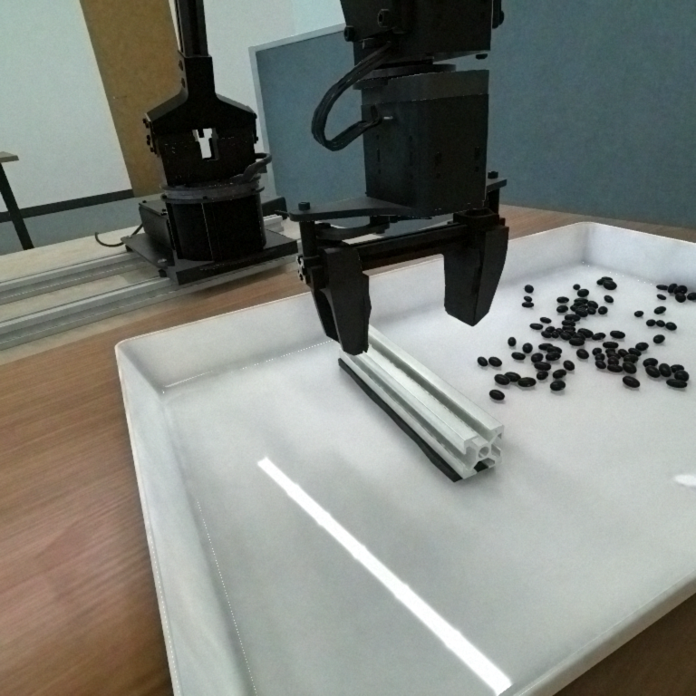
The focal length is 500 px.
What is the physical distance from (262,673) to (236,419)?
13.6 cm

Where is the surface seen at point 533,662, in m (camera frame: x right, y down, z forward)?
(0.053, 0.090, 0.142)

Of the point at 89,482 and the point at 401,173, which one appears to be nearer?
the point at 401,173

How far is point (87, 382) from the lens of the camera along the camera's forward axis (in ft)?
1.05

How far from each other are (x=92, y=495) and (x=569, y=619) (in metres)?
0.20

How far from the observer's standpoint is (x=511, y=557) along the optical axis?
0.17 meters

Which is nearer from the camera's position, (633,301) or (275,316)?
(275,316)

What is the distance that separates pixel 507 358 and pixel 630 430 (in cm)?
8.2

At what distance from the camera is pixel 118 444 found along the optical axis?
25.7 cm

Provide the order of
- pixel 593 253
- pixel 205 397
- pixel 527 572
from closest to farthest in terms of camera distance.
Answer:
pixel 527 572, pixel 205 397, pixel 593 253

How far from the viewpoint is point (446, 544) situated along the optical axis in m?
0.18

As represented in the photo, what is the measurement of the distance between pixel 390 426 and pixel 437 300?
15.0cm

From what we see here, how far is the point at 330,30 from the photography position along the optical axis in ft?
3.31

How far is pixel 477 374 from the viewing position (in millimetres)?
281

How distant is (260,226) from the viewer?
512mm

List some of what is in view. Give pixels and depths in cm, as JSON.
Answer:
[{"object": "silver aluminium profile bar", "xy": [419, 403], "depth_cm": 21.9}]

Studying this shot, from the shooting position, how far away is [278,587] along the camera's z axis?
0.17 meters

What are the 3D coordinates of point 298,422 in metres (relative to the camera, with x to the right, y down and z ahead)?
(-0.025, 0.039, 0.255)
